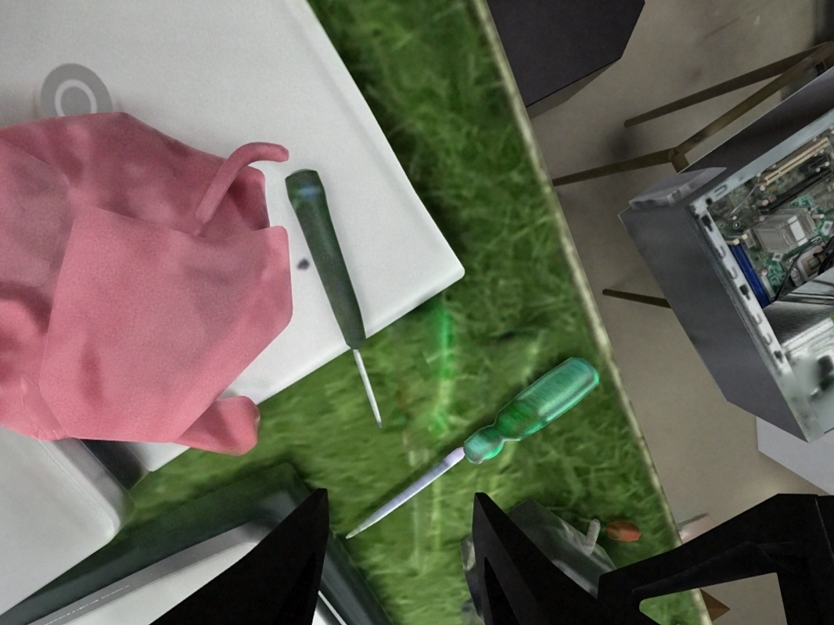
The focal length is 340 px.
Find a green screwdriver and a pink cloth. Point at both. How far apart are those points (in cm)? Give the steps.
Green screwdriver: pixel (526, 419), depth ~ 17.9 cm
Pink cloth: pixel (177, 245), depth ~ 13.1 cm
Gap in the image plane ~ 17.2 cm
Depth gap = 17.9 - 13.1 = 4.8 cm
Distance = sqrt(gap in the image plane**2 + depth gap**2) = sqrt(17.2**2 + 4.8**2) = 17.9 cm
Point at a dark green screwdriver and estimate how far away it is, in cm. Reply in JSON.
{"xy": [345, 308], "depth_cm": 16.4}
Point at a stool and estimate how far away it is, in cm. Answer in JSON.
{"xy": [675, 156], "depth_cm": 47.9}
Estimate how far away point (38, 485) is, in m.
0.18
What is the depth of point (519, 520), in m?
0.20
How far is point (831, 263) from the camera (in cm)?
49.2
